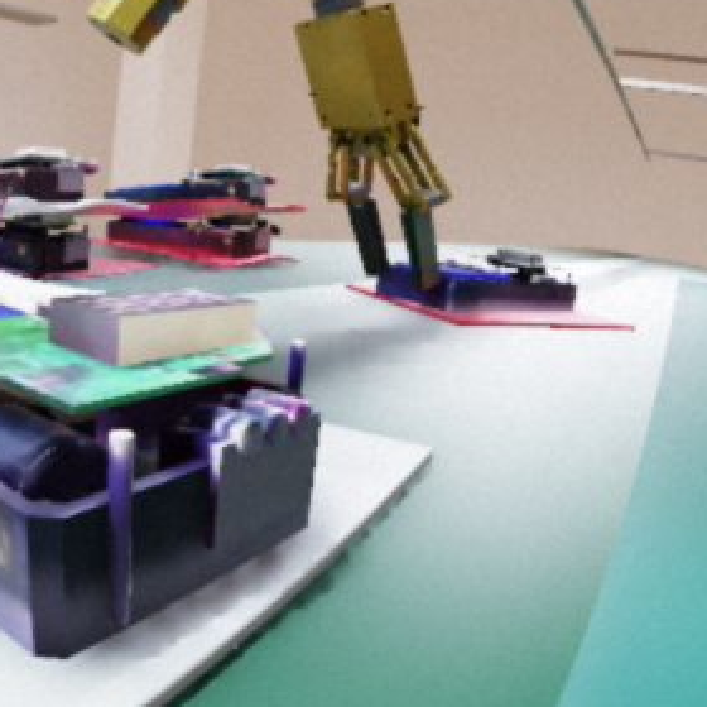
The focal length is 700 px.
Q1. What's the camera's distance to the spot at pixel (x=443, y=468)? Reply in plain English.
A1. The spot at pixel (x=443, y=468) has a depth from the camera of 237 millimetres.

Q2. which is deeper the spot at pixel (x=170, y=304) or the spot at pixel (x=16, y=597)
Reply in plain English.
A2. Of the two, the spot at pixel (x=170, y=304) and the spot at pixel (x=16, y=597), the farther is the spot at pixel (x=170, y=304).

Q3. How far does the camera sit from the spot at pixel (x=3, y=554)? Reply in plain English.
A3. Seen from the camera, the spot at pixel (x=3, y=554) lies at a depth of 102 millimetres.

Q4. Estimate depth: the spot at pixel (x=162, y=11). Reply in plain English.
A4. Relative to the camera, the spot at pixel (x=162, y=11) sits at a depth of 652 millimetres.

